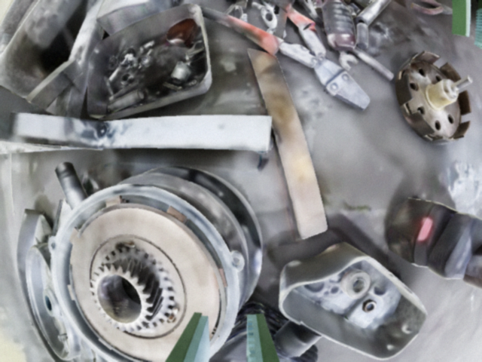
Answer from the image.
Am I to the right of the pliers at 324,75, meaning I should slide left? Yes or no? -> No
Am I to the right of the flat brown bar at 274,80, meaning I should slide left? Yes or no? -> No
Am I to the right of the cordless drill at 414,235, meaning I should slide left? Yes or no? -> No
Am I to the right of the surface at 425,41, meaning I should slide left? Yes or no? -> No
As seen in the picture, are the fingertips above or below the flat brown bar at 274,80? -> Below
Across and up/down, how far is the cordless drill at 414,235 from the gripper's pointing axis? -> Right by 18.4 cm; up by 2.6 cm
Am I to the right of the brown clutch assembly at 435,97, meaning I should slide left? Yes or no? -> No
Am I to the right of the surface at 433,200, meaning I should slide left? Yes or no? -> No
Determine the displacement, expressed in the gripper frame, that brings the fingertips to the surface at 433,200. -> Right by 26.2 cm; up by 6.1 cm; forward by 12.6 cm
